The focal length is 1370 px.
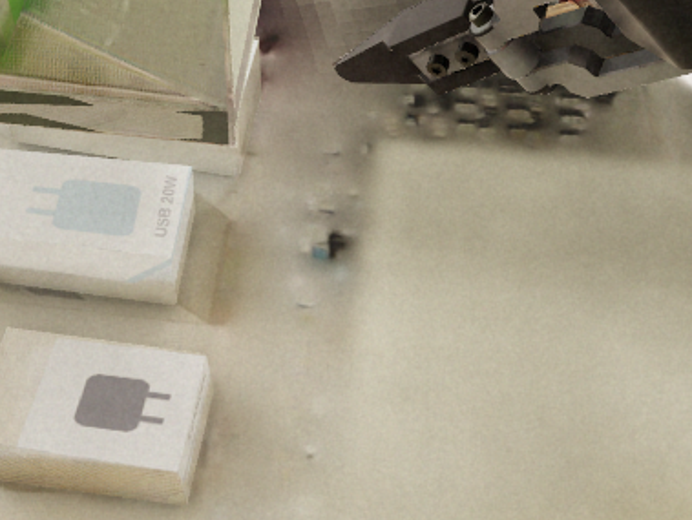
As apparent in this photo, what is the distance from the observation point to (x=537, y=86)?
32.0 cm

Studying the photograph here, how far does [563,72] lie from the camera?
31.4 cm

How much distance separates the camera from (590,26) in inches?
12.41

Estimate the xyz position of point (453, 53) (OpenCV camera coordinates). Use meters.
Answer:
(0.027, -0.051, 0.337)

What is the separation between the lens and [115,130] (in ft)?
1.908

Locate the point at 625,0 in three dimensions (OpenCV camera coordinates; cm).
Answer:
(5.7, -5.3, 27.7)

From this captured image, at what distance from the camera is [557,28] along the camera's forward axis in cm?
32.1

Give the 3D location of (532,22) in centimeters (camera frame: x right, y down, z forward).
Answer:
(4.1, -5.3, 30.3)

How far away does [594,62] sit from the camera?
0.311 meters

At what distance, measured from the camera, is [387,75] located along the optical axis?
365 millimetres

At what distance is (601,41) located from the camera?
1.044 ft

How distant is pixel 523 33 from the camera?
30.7 centimetres
